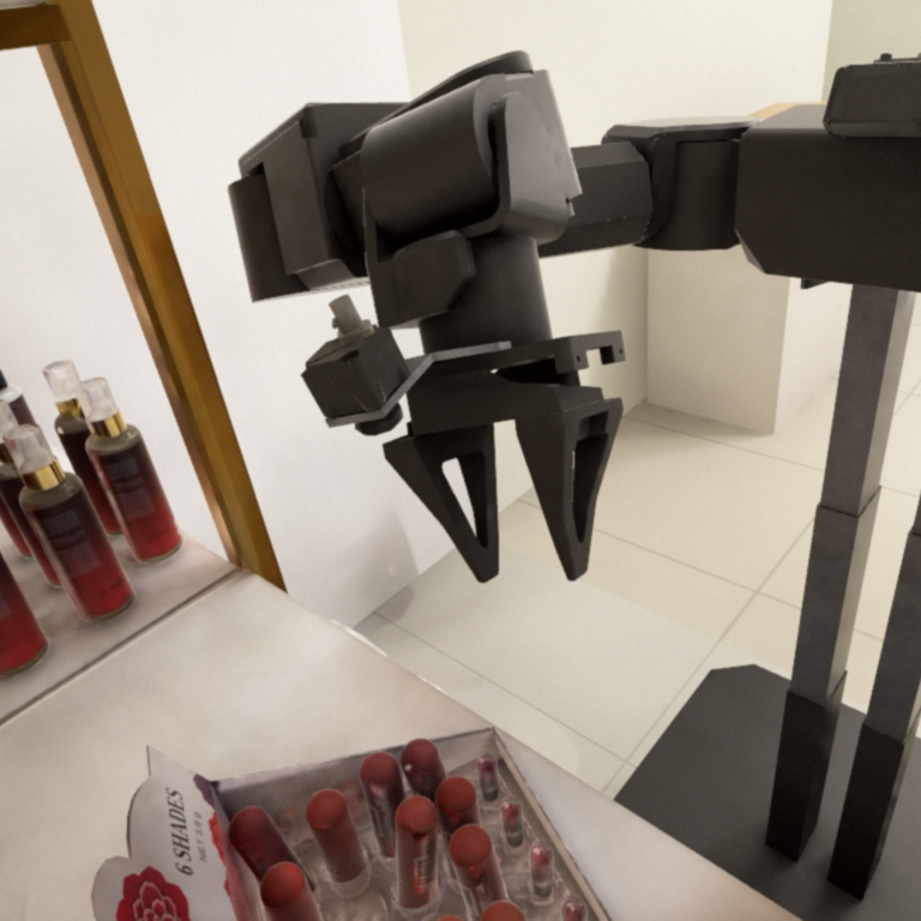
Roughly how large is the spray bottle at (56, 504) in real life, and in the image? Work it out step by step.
Physical size ~ 18.3 cm
Edges: (15, 427), (116, 616)
Size in pixels = sqrt((116 - 15)**2 + (616 - 427)**2) = 214 px
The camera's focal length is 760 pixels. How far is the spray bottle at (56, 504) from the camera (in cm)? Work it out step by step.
Distance = focal length * physical size / size in pixels = 760 * 18.3 / 214 = 65.0 cm
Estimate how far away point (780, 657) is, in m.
1.816
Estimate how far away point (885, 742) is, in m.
0.944
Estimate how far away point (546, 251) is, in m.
0.630
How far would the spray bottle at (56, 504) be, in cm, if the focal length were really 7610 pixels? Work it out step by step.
Distance = focal length * physical size / size in pixels = 7610 * 18.3 / 214 = 650.8 cm
